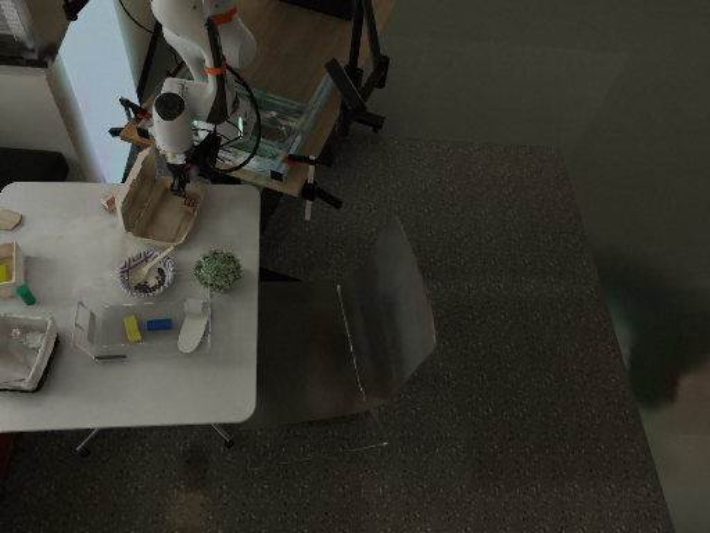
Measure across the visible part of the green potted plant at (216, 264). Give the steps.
Real size ≈ 11.1 cm
Edges: (206, 254), (235, 283)
Size in pixels = sqrt((235 - 206)^2 + (283 - 254)^2) = 41 px
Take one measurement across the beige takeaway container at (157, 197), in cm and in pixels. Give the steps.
Real size ≈ 21.7 cm
Edges: (125, 181), (195, 217)
Size in pixels = sqrt((195 - 125)^2 + (217 - 181)^2) = 79 px
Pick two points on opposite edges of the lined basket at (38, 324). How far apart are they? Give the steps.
Real size ≈ 19.0 cm
Edges: (29, 315), (29, 392)
Size in pixels = 392 - 315 = 77 px
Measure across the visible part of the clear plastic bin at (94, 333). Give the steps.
Real size ≈ 33.9 cm
Edges: (74, 321), (213, 313)
Size in pixels = sqrt((213 - 74)^2 + (321 - 313)^2) = 139 px
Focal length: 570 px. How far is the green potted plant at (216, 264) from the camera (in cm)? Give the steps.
Distance = focal length * real size / size in pixels = 570 * 11.1 / 41 = 154.3 cm
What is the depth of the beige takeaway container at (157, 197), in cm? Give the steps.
Distance = focal length * real size / size in pixels = 570 * 21.7 / 79 = 156.6 cm
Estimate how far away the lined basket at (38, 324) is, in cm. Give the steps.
Distance = focal length * real size / size in pixels = 570 * 19.0 / 77 = 140.6 cm
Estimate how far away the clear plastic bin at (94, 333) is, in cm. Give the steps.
Distance = focal length * real size / size in pixels = 570 * 33.9 / 139 = 139.0 cm
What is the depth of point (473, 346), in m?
2.406
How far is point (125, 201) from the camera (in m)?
1.595
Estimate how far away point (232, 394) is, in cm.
143.7
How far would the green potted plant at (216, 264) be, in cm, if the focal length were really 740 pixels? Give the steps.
Distance = focal length * real size / size in pixels = 740 * 11.1 / 41 = 200.3 cm
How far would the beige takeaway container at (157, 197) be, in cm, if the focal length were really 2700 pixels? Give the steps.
Distance = focal length * real size / size in pixels = 2700 * 21.7 / 79 = 741.6 cm
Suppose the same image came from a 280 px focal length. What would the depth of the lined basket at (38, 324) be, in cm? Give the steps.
Distance = focal length * real size / size in pixels = 280 * 19.0 / 77 = 69.1 cm
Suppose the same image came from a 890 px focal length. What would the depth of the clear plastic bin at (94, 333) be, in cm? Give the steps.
Distance = focal length * real size / size in pixels = 890 * 33.9 / 139 = 217.1 cm
